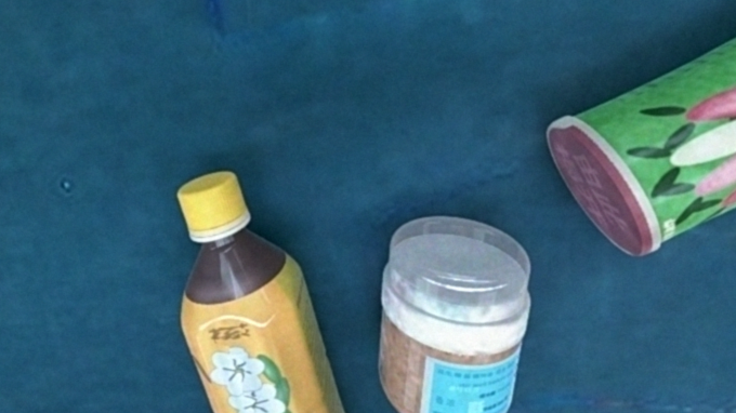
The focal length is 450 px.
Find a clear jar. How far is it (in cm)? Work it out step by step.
Location: (420, 378)
Opposite edges: (378, 364), (511, 395)
Apparent size = √((511 - 378)² + (395 - 364)²) = 137 px
Actual size ≈ 6.4 cm
Depth = focal length · actual size / apparent size = 450 · 6.4 / 137 = 21.0 cm
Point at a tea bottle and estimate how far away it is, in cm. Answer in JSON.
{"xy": [257, 289], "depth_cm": 21.4}
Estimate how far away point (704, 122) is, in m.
0.174
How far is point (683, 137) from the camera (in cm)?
17.5
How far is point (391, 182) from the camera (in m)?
0.252
